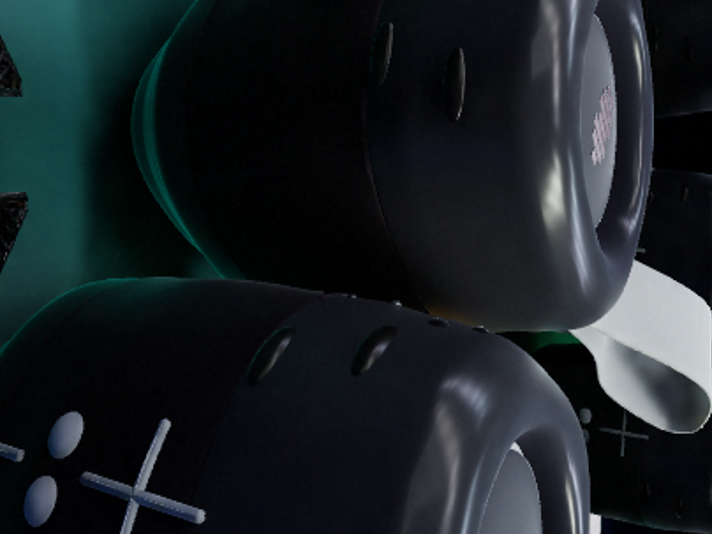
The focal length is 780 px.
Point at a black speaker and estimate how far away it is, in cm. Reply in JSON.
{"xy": [307, 74], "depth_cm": 19.4}
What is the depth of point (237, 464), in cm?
13.5
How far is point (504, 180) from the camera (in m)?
0.173
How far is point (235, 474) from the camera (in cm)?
13.5
